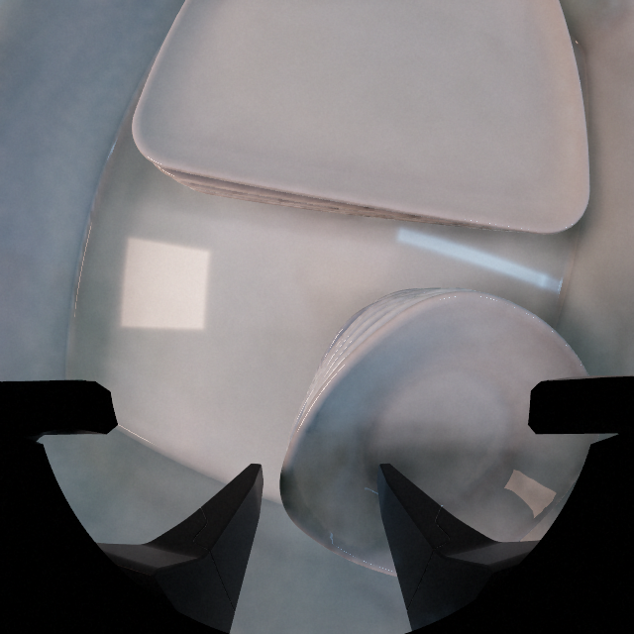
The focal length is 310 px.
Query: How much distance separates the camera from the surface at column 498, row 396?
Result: 12.1 cm
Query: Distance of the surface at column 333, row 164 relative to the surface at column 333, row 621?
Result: 23.5 cm
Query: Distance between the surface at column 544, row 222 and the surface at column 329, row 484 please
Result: 14.6 cm
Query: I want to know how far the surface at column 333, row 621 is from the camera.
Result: 11.4 cm
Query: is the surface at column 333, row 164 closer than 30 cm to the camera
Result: Yes
